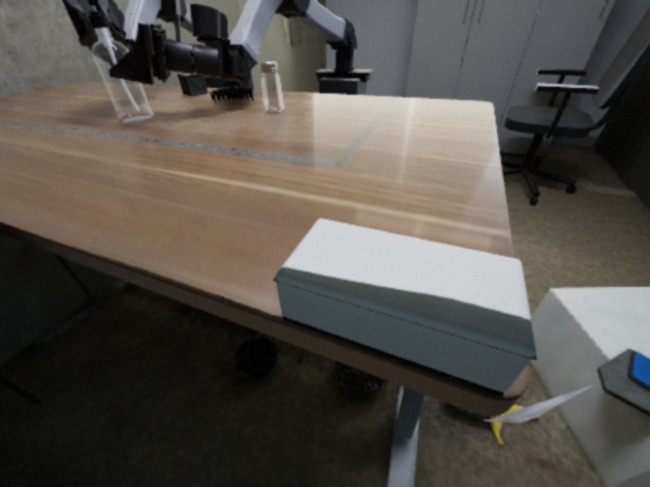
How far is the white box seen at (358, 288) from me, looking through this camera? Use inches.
roughly 6.5 inches
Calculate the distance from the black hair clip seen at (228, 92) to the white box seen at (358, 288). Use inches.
roughly 30.5 inches
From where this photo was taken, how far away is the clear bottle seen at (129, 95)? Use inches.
roughly 23.2 inches
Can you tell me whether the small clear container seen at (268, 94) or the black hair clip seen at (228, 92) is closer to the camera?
the small clear container
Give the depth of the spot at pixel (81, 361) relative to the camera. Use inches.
roughly 43.4 inches
